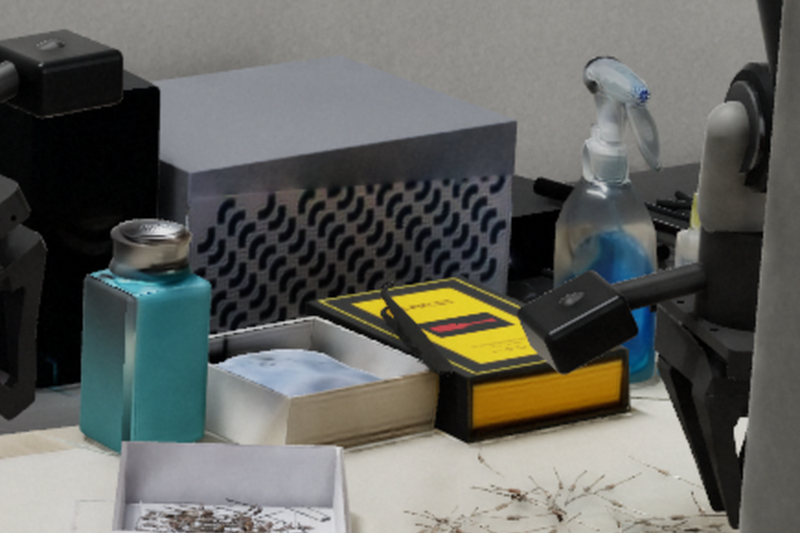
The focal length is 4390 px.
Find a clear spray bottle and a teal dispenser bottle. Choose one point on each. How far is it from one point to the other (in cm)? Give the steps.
Clear spray bottle: at (615, 243), depth ≈ 231.9 cm
Teal dispenser bottle: at (137, 324), depth ≈ 216.5 cm
Offset across the image ≈ 24.5 cm
Depth offset = 231.9 - 216.5 = 15.4 cm
Total distance = sqrt(offset across the image^2 + depth offset^2) = sqrt(24.5^2 + 15.4^2) = 28.9 cm
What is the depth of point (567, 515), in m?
2.15
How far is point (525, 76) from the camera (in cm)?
272.7
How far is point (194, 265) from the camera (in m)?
2.32
